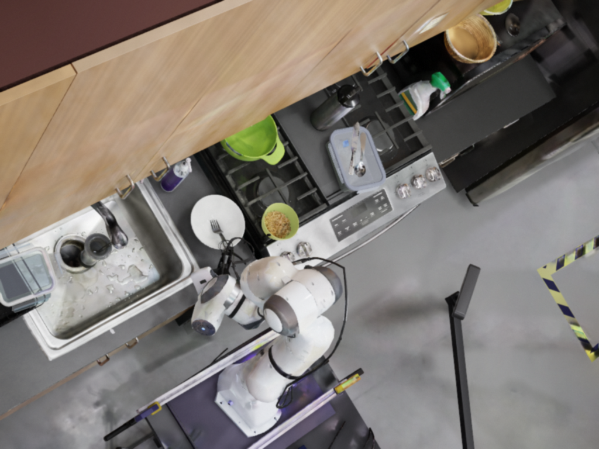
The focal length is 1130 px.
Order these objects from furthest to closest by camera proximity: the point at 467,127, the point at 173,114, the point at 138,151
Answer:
the point at 467,127, the point at 138,151, the point at 173,114

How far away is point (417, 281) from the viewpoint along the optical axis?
4.79 m

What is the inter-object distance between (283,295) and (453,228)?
2.31 metres

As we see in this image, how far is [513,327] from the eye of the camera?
492.7 cm

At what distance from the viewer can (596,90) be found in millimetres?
4136

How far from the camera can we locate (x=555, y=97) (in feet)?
14.10

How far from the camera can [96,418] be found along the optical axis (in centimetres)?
404.4

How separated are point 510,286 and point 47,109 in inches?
136.25

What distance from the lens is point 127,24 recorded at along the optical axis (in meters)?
1.81

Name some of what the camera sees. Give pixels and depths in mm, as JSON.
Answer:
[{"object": "appliance door", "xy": [553, 145], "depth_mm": 4416}]

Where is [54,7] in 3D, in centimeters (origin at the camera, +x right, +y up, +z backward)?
(-38.6, 34.1, -177.1)

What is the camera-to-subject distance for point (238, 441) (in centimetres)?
331.7

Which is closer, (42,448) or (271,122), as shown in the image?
(271,122)

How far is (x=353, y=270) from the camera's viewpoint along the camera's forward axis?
184.25 inches

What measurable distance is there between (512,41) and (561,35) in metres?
0.38

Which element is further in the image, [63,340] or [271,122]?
[271,122]

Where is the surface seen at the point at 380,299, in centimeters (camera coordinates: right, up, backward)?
(33.7, -31.1, -469.2)

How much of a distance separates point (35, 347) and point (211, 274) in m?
0.54
